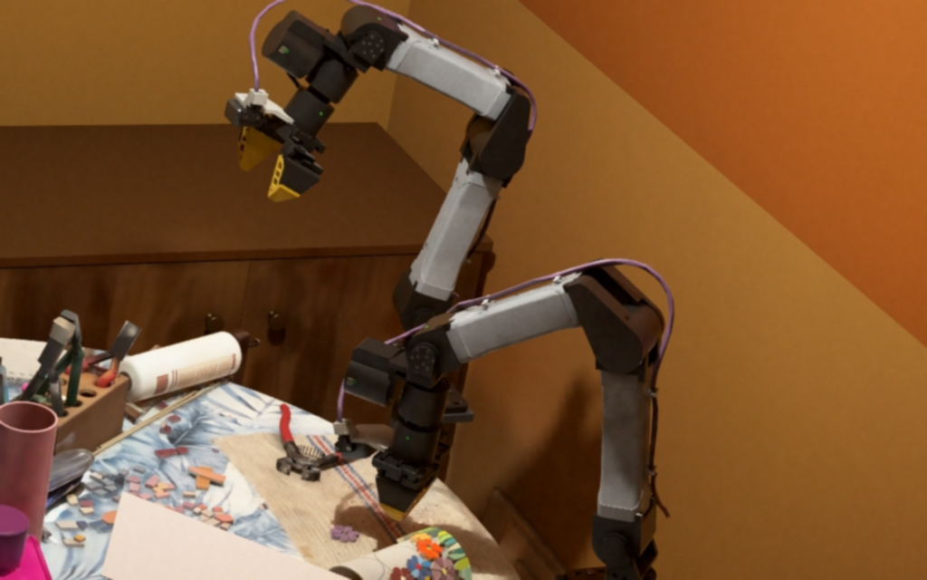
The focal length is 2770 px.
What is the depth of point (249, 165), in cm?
375.9
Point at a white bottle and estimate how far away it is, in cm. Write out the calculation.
Position in the image: (211, 351)
Edge pixels: (180, 343), (191, 385)
Span in the image = sqrt((191 - 180)^2 + (385 - 343)^2) = 43 px
Physical span: about 6.0 cm
Distance from the camera = focal length * physical span / span in the image = 2770 * 6.0 / 43 = 386.5 cm
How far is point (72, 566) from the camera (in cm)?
335.4
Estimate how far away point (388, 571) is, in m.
3.277
